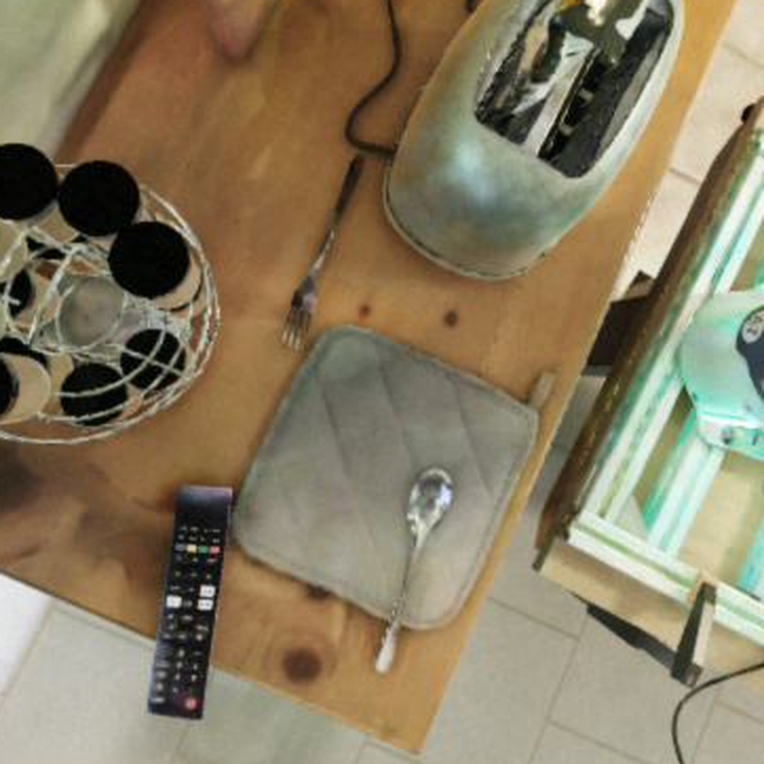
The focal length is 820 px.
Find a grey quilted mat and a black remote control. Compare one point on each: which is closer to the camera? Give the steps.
Grey quilted mat: pixel (431, 410), depth ≈ 70.9 cm
Black remote control: pixel (197, 627), depth ≈ 64.4 cm
Comparison: 64.4 < 70.9
Closer: black remote control
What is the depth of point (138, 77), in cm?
71.6
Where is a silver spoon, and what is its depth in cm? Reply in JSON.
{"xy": [435, 486], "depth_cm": 69.6}
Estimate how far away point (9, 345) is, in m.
0.56
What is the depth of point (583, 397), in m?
1.66
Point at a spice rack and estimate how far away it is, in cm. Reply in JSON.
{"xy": [98, 300], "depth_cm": 68.1}
